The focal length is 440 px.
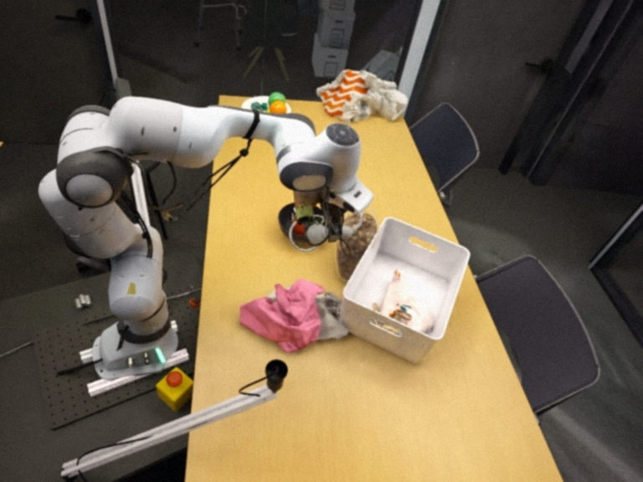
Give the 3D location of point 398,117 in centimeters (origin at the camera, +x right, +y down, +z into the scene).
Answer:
(38.4, -61.9, 223.1)

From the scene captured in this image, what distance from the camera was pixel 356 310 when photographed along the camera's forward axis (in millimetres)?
1218

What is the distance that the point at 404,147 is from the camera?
2.048 meters

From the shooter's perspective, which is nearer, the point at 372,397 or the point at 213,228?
the point at 372,397

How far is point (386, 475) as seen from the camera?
41.47 inches

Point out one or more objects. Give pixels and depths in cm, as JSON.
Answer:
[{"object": "crumpled cloth", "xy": [290, 327], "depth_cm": 120.0}, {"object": "chair", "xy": [551, 327], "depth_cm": 136.0}, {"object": "white basket", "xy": [434, 283], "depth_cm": 149.0}, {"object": "crumpled striped bag", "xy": [375, 95], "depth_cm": 210.6}]

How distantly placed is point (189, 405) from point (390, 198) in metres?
1.049

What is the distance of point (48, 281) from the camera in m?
2.442

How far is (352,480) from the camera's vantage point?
3.398 ft

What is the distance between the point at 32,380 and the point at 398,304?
3.419ft

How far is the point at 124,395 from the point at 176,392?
0.500ft

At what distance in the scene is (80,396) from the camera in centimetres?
117.1

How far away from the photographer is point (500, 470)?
43.17 inches

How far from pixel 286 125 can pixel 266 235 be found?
2.130ft

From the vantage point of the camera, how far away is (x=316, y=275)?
1.449 m

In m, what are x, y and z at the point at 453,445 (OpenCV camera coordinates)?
(0.333, 0.517, 1.124)

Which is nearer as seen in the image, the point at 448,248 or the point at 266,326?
the point at 266,326

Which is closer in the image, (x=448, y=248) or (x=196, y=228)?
(x=448, y=248)
